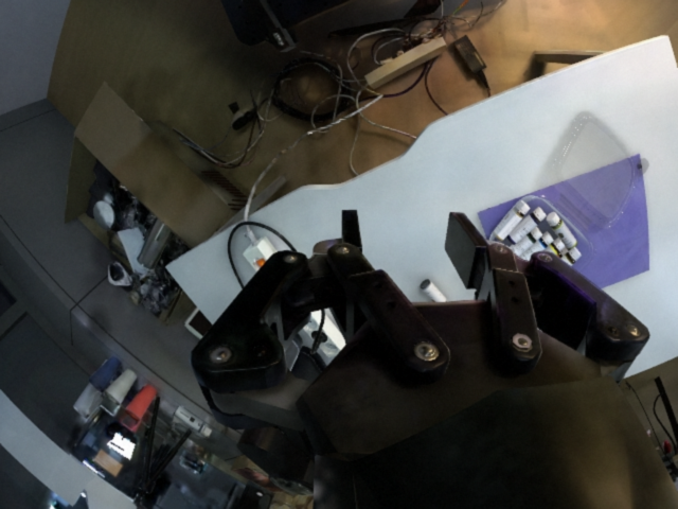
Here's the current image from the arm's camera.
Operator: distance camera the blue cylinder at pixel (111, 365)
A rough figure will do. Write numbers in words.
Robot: one hundred twelve centimetres
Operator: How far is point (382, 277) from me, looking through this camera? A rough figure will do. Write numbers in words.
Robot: ten centimetres
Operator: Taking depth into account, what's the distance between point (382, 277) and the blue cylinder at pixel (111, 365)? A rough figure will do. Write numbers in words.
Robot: one hundred forty-five centimetres
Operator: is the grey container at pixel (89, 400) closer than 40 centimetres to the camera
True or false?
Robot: false
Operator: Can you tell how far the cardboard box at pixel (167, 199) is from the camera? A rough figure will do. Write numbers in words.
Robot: one hundred four centimetres
